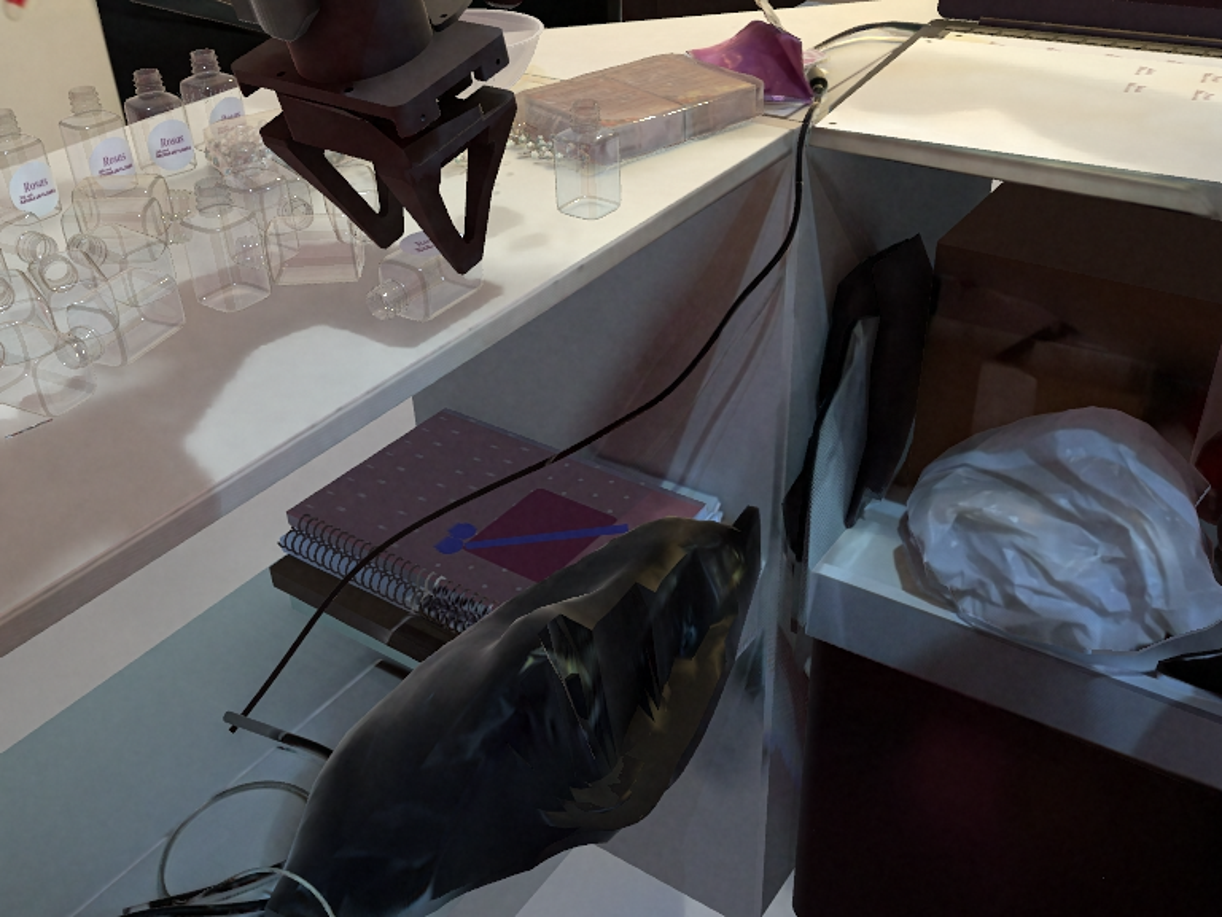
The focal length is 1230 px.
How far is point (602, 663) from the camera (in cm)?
63.8
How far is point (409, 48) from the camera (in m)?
0.48
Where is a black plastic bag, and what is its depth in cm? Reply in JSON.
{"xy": [517, 721], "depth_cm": 60.0}
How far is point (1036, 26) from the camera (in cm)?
90.5
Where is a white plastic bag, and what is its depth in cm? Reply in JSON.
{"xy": [1093, 494], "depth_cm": 85.9}
